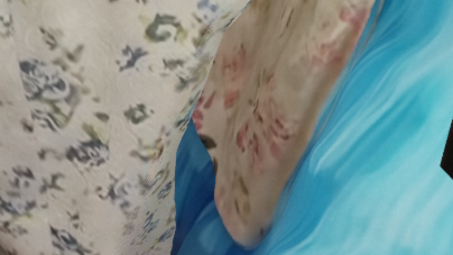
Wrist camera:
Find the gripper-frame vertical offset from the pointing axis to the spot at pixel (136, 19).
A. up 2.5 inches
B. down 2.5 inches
B.
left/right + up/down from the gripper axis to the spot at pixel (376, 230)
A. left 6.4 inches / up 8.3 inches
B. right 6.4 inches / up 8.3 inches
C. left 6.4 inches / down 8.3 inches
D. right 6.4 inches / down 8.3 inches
D.
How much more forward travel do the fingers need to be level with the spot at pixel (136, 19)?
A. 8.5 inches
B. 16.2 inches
B.
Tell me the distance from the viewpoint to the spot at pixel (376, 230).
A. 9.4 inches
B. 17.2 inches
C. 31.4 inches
B.
